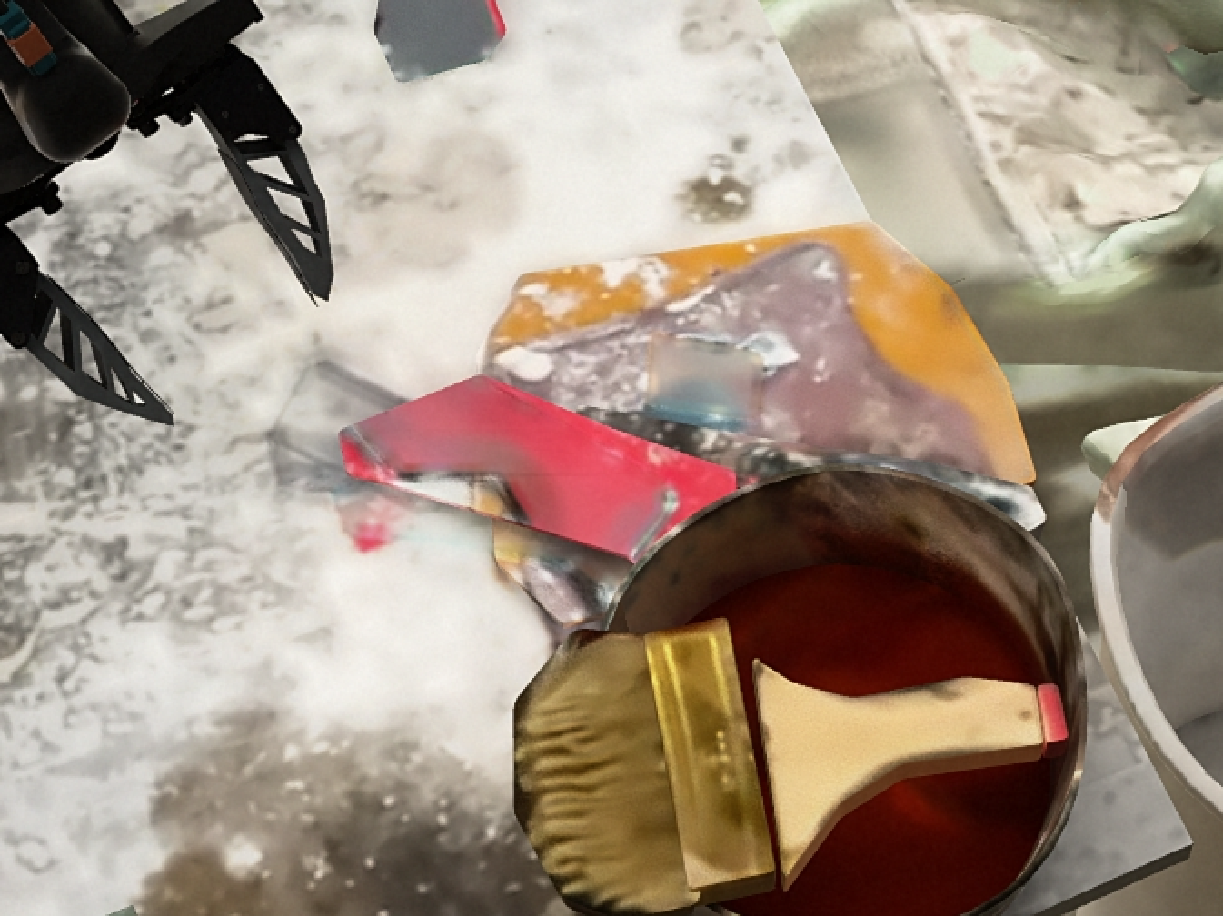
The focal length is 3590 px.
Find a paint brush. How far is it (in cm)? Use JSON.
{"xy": [627, 836], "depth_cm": 115.6}
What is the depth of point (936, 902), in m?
1.22
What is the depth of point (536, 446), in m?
1.31
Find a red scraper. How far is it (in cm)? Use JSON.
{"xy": [491, 428], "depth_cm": 131.2}
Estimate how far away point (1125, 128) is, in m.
1.88
